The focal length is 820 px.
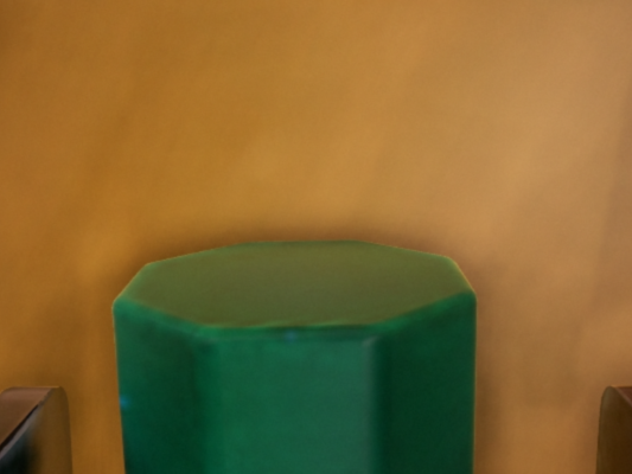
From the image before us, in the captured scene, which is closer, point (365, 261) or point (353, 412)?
point (353, 412)

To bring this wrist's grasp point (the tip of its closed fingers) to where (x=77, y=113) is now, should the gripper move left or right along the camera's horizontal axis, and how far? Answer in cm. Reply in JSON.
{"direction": "left", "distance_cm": 3.3}

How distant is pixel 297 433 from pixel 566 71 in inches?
2.35

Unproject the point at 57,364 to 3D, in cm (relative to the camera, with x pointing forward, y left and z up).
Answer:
(11.4, 3.6, -1.8)

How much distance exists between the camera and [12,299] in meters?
0.112

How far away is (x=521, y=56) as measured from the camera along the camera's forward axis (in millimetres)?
104

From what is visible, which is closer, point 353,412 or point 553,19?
point 353,412

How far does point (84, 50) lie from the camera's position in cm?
10.5

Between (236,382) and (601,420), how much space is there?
1.77 inches

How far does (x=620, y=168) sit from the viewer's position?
10.7cm

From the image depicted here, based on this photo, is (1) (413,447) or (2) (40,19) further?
(2) (40,19)

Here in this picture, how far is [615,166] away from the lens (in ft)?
0.352

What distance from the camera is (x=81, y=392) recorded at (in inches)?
4.51

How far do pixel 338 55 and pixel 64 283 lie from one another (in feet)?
0.156

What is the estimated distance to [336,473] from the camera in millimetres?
75

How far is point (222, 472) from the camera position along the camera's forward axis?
0.075 meters

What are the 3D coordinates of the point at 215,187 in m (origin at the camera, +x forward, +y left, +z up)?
(0.108, 0.013, 0.006)

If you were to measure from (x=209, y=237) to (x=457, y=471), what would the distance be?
4.5cm

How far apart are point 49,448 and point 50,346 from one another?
0.029 metres

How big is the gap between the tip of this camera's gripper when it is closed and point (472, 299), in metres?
0.029

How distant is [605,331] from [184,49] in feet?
0.222

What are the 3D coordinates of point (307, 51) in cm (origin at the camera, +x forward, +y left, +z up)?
(10.4, 0.1, 2.4)

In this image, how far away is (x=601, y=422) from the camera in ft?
0.305

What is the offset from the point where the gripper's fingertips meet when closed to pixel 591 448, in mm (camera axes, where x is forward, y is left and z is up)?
(15, -37, -5)
